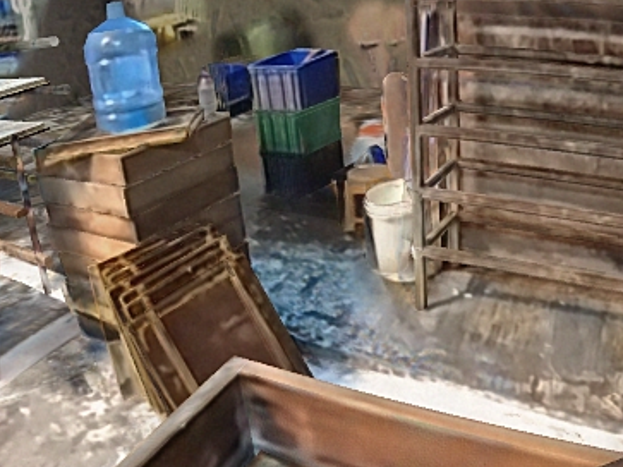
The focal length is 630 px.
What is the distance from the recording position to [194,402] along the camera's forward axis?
45.4 centimetres

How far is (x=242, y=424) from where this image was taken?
1.647 ft

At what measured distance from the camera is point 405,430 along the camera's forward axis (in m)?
0.42

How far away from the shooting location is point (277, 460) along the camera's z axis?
1.647 feet

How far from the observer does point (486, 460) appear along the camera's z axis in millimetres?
399

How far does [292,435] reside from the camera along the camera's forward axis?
48.7 cm

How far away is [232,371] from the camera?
1.601ft
